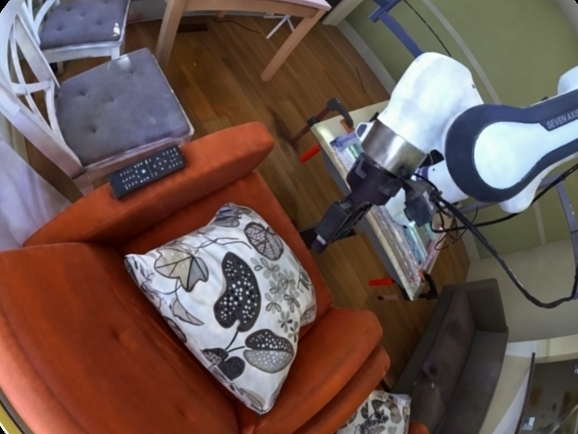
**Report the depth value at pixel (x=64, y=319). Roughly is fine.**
Around 22 centimetres.

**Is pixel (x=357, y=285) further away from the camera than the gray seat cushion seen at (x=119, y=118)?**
yes

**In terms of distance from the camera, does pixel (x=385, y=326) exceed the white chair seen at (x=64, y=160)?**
yes

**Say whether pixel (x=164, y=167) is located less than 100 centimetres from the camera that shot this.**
yes

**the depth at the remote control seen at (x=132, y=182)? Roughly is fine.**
I'd say 40 centimetres.

